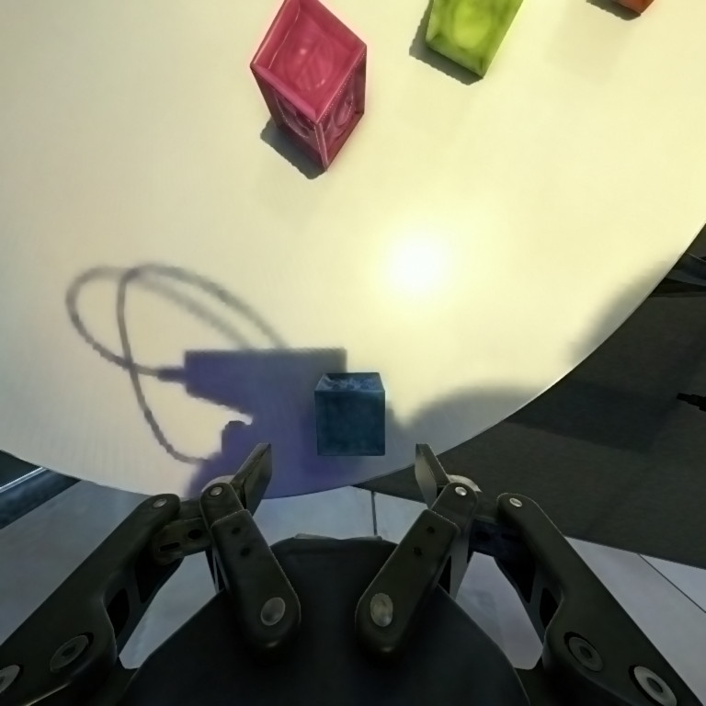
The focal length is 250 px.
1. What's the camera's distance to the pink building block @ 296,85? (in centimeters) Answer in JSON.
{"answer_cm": 15.7}
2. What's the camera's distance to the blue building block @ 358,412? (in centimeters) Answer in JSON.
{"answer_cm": 19.0}
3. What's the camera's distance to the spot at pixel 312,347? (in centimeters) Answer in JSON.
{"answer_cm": 23.5}
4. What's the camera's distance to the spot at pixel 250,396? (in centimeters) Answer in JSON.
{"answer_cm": 24.5}
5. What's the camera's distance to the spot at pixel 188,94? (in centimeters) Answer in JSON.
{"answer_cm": 20.2}
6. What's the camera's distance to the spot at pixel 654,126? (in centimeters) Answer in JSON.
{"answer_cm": 19.9}
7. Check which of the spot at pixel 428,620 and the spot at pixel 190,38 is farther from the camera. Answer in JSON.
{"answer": "spot at pixel 190,38"}
